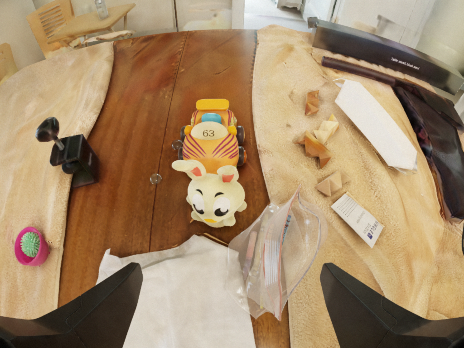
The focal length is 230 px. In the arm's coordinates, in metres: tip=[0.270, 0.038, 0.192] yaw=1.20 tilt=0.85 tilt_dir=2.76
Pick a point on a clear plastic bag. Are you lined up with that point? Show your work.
Clear plastic bag: at (253, 262)
Spot straight below the gripper: (229, 291)
Offset right in the image ~ 0.029 m
Offset up in the image ~ 0.035 m
Image right, in the arm's axes = (cos(yaw), sin(yaw)) = (cos(1.20), sin(1.20)) = (0.362, 0.932)
Image up, in the arm's axes = (-sin(yaw), cos(yaw)) = (-0.932, 0.362)
Move = offset right * image right + offset up * image up = 0.029 * (0.362, 0.932) + 0.035 * (-0.932, 0.362) = (-0.022, 0.040) m
Goal = tip + move = (0.270, 0.038) + (-0.022, 0.040) = (0.248, 0.078) m
Length of the move = sqrt((-0.022)**2 + 0.040**2) = 0.046 m
Lined up (within 0.02 m)? 0.046 >= 0.02, so no
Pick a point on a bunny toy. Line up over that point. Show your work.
Bunny toy: at (205, 199)
Spot straight below the gripper: (229, 291)
Offset right in the image ~ -0.023 m
Offset up in the image ~ 0.084 m
Image right, in the arm's axes = (cos(yaw), sin(yaw)) = (cos(1.20), sin(1.20)) = (0.362, 0.932)
Image up, in the arm's axes = (-sin(yaw), cos(yaw)) = (-0.932, 0.362)
Move = offset right * image right + offset up * image up = -0.023 * (0.362, 0.932) + 0.084 * (-0.932, 0.362) = (-0.087, 0.009) m
Goal = tip + move = (0.270, 0.038) + (-0.087, 0.009) = (0.183, 0.047) m
Length of the move = sqrt((-0.087)**2 + 0.009**2) = 0.087 m
Already lined up (within 0.02 m)? 0.087 >= 0.02, so no
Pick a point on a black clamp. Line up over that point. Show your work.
Black clamp: at (81, 158)
Spot straight below the gripper: (229, 291)
Offset right in the image ~ -0.209 m
Offset up in the image ~ 0.155 m
Image right, in the arm's axes = (cos(yaw), sin(yaw)) = (cos(1.20), sin(1.20)) = (0.362, 0.932)
Image up, in the arm's axes = (-sin(yaw), cos(yaw)) = (-0.932, 0.362)
Move = offset right * image right + offset up * image up = -0.209 * (0.362, 0.932) + 0.155 * (-0.932, 0.362) = (-0.220, -0.139) m
Goal = tip + move = (0.270, 0.038) + (-0.220, -0.139) = (0.050, -0.101) m
Length of the move = sqrt((-0.220)**2 + (-0.139)**2) = 0.260 m
Already lined up (within 0.02 m)? 0.260 >= 0.02, so no
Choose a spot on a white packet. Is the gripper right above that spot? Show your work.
White packet: at (353, 216)
Spot straight below the gripper: (229, 291)
Offset right in the image ~ 0.166 m
Offset up in the image ~ 0.085 m
Image right, in the arm's axes = (cos(yaw), sin(yaw)) = (cos(1.20), sin(1.20)) = (0.362, 0.932)
Image up, in the arm's axes = (-sin(yaw), cos(yaw)) = (-0.932, 0.362)
Move = offset right * image right + offset up * image up = 0.166 * (0.362, 0.932) + 0.085 * (-0.932, 0.362) = (-0.019, 0.185) m
Goal = tip + move = (0.270, 0.038) + (-0.019, 0.185) = (0.251, 0.223) m
Length of the move = sqrt((-0.019)**2 + 0.185**2) = 0.186 m
Lined up (within 0.02 m)? 0.186 >= 0.02, so no
